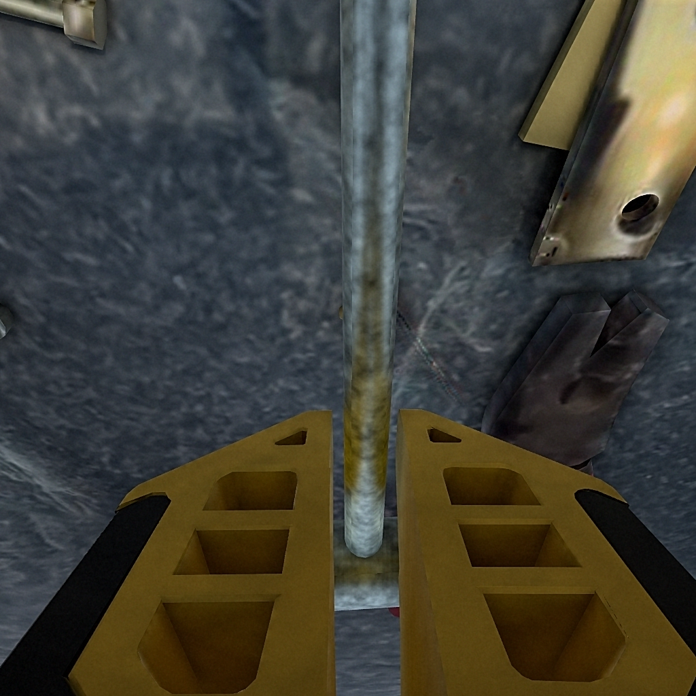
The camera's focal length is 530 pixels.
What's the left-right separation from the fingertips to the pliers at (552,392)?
5.7 centimeters right to line up with the pliers at (552,392).
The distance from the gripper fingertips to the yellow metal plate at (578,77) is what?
I estimate 8.0 centimeters.
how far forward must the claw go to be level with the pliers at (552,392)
Around 4.8 centimeters to go.
